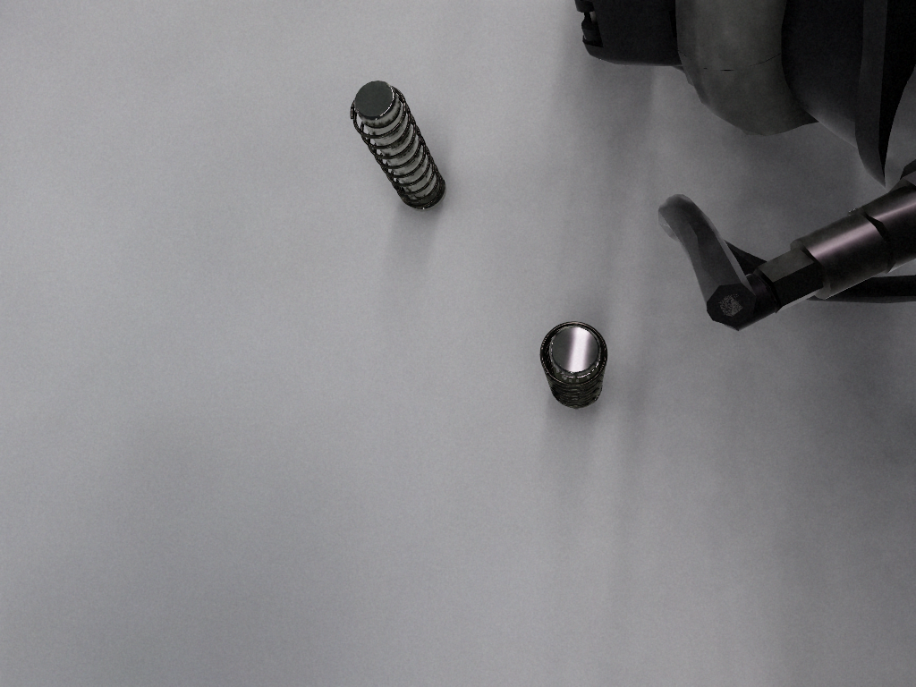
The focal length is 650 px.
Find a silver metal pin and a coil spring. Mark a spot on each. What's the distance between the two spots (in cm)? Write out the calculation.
Silver metal pin: pixel (379, 116), depth ≈ 17.4 cm
Coil spring: pixel (387, 133), depth ≈ 17.8 cm
Gap in the image plane ≈ 0.4 cm
Depth gap = 17.8 − 17.4 = 0.4 cm
Straight-line distance = √(gap in the image plane² + depth gap²) = √(0.4² + 0.4²) = 0.6 cm
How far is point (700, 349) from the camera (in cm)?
20.3
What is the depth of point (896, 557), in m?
0.182
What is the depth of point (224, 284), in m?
0.238
